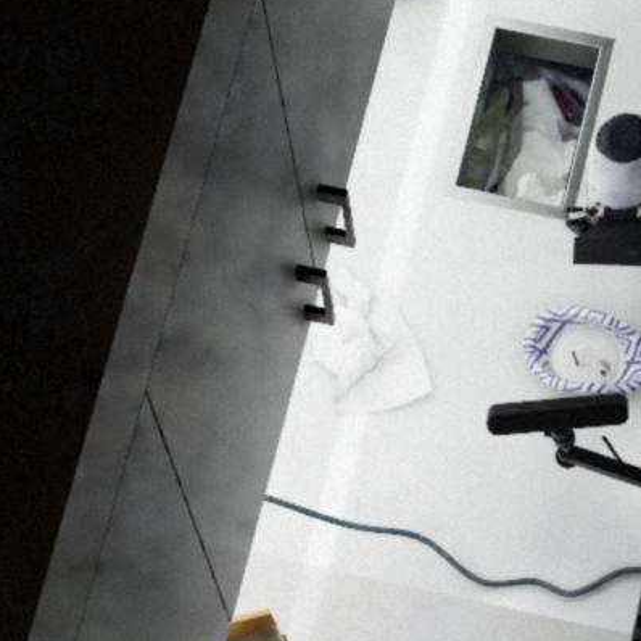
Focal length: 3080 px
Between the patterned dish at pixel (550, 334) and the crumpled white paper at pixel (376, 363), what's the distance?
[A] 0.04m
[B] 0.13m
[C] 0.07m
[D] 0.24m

D

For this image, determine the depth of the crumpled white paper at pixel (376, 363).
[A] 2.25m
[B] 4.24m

B

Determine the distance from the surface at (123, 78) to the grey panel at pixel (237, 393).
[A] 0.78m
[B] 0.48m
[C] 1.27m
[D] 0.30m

B

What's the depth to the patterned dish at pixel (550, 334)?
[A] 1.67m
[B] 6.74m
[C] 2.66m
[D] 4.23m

D

